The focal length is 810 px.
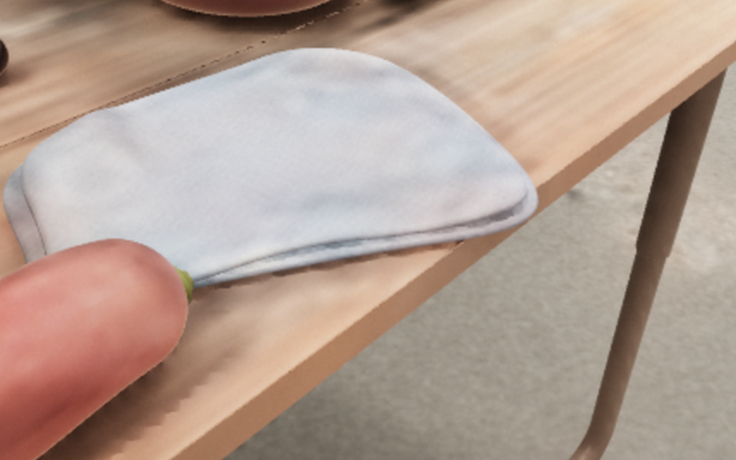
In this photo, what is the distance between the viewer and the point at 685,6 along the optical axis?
1.272 ft

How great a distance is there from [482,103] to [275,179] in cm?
9.6

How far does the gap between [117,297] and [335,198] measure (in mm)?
82

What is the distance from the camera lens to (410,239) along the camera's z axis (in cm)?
24.1

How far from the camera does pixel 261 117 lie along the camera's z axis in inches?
11.31

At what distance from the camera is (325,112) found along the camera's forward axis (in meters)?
0.29

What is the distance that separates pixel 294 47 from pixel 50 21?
4.05 inches

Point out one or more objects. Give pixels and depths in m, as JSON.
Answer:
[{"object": "orange red chili pepper", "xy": [50, 330], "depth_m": 0.176}, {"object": "pale flat slab", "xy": [277, 146], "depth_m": 0.274}]

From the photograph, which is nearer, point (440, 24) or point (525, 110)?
point (525, 110)

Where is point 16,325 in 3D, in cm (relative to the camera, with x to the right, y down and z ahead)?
(-7.1, 2.0, 17.4)

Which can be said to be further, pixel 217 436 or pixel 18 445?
pixel 217 436

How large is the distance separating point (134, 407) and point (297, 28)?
0.21 m

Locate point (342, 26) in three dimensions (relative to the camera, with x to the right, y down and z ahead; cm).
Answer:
(-1.0, -8.8, 36.3)

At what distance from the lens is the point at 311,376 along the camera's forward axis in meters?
0.22

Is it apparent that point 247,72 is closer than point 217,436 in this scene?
No

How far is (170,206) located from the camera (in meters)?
0.25

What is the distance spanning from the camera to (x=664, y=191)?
511 millimetres

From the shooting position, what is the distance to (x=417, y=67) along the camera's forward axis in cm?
33.4
